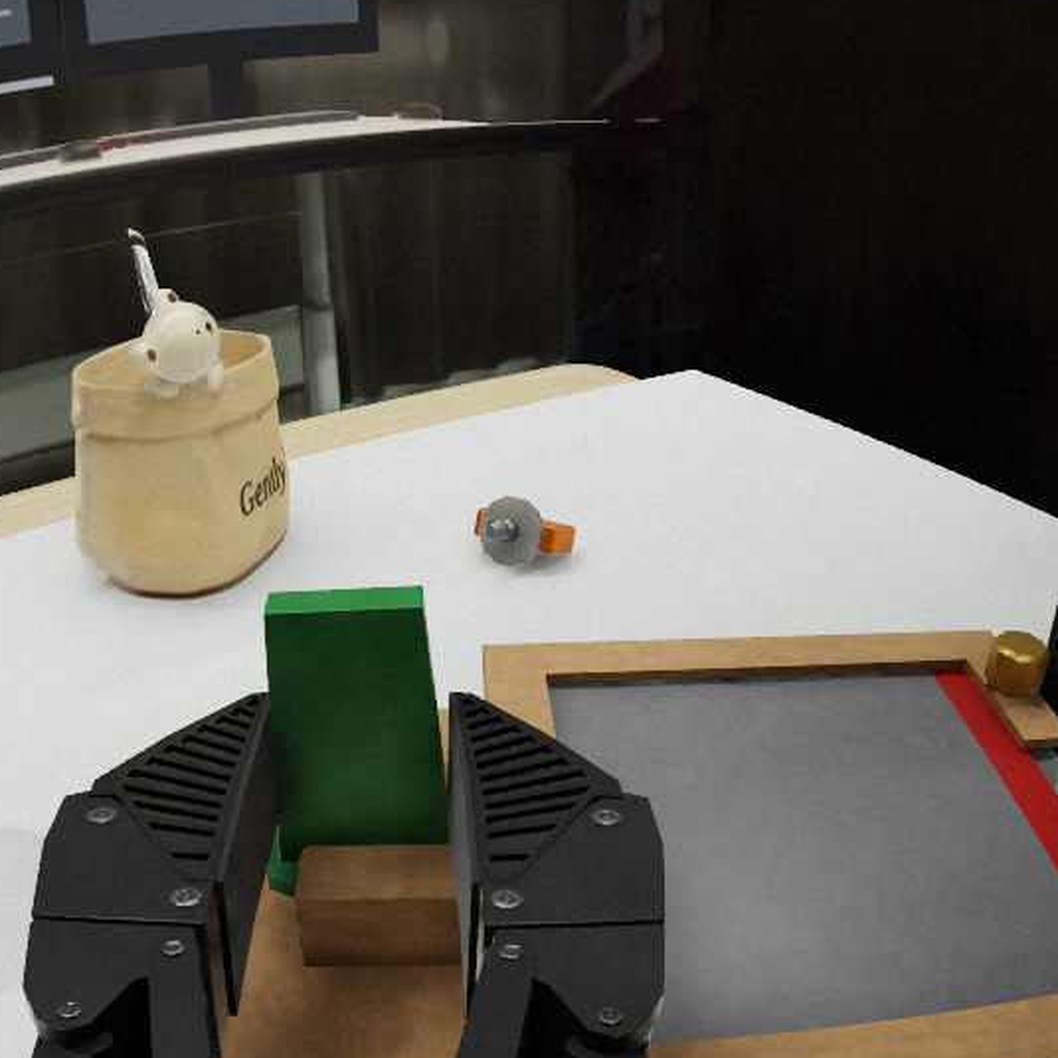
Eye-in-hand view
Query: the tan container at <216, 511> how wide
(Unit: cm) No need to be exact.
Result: 7 centimetres
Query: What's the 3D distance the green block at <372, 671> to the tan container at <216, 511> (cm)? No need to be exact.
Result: 17 centimetres
